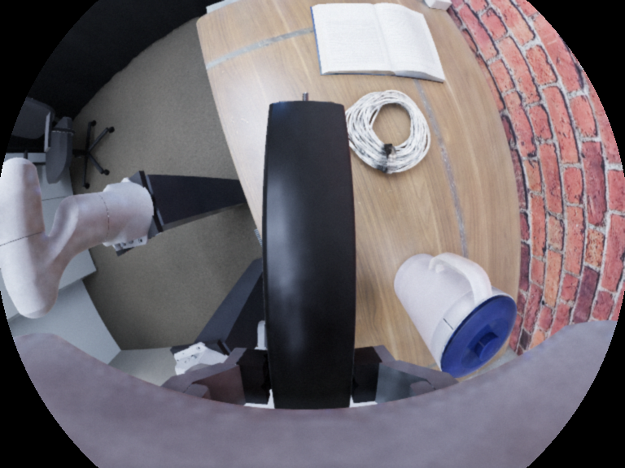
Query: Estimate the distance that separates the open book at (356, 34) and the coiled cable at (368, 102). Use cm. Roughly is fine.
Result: 21 cm.
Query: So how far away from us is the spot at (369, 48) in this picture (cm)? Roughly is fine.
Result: 36 cm.
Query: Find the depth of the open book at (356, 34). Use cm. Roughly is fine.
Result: 35 cm.
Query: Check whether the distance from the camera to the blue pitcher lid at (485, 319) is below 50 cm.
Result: Yep.
